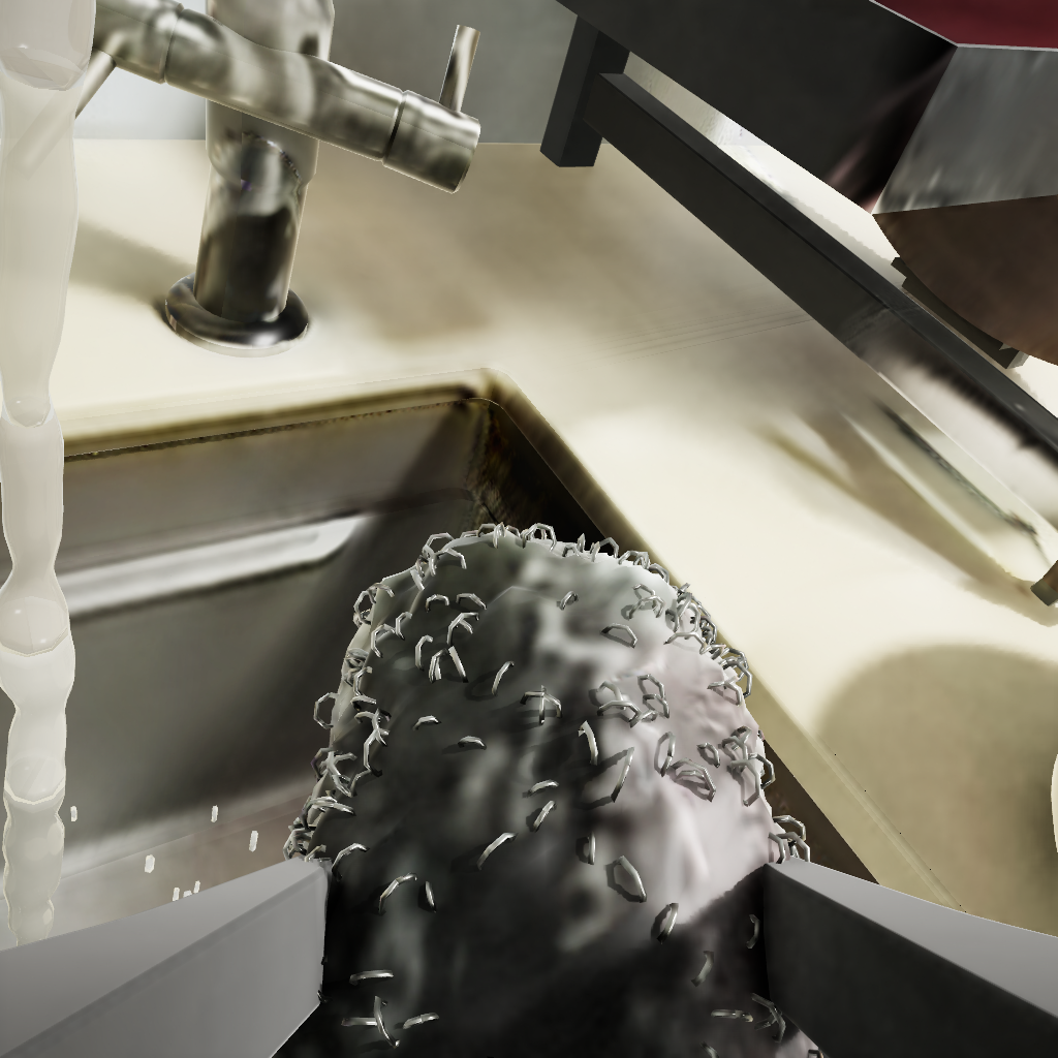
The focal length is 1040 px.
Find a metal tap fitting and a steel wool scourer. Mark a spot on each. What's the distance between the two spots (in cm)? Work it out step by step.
Metal tap fitting: pixel (431, 148), depth ≈ 25.2 cm
Steel wool scourer: pixel (528, 690), depth ≈ 8.4 cm
Offset across the image ≈ 10.8 cm
Depth offset = 25.2 − 8.4 = 16.8 cm
Distance = √(offset across the image² + depth offset²) = √(10.8² + 16.8²) = 20.0 cm
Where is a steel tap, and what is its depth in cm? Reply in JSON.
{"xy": [277, 127], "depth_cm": 25.6}
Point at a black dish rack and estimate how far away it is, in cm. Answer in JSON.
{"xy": [778, 238], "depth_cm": 35.9}
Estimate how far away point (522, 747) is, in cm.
8.2
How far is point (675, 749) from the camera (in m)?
0.082
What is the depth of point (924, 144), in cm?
20.9
